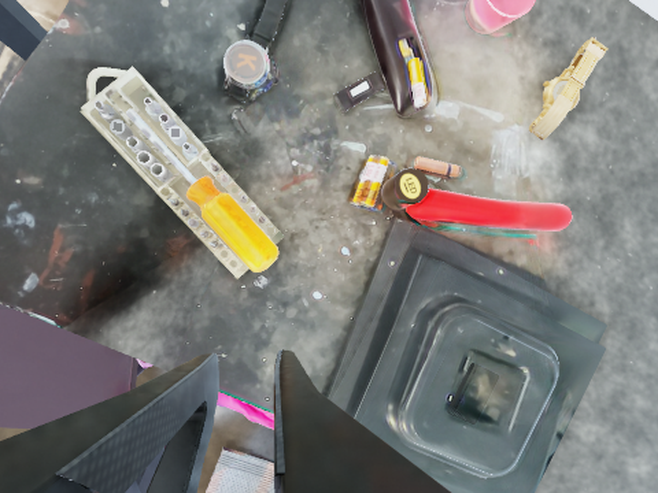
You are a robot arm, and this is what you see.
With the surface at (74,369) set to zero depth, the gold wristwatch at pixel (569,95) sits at -12.9 centimetres.
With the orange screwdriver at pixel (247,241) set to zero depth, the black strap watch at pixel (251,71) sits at 3.6 centimetres.
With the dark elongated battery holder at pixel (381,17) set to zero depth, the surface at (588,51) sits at 4.7 centimetres.
